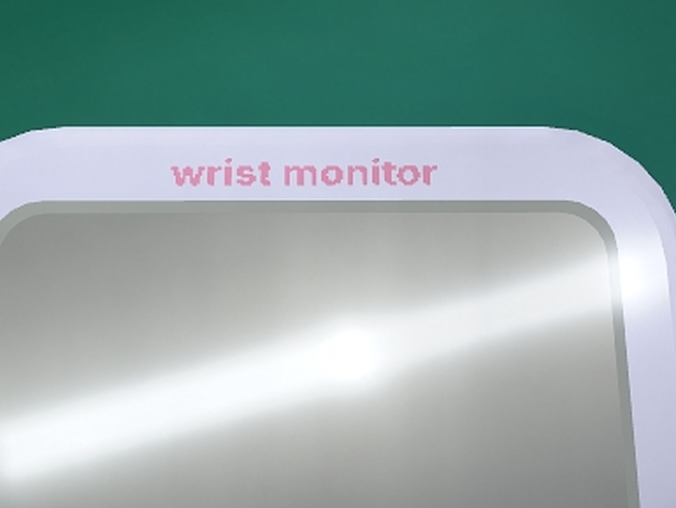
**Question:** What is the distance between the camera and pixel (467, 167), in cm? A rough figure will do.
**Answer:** 8 centimetres

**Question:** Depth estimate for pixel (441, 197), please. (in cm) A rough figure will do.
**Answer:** 8 centimetres

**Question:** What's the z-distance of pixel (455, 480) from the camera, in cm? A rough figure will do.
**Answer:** 7 centimetres

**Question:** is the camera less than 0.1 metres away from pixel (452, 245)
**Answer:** yep

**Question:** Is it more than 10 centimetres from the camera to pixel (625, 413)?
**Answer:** nope

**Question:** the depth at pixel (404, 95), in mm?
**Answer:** 169 millimetres

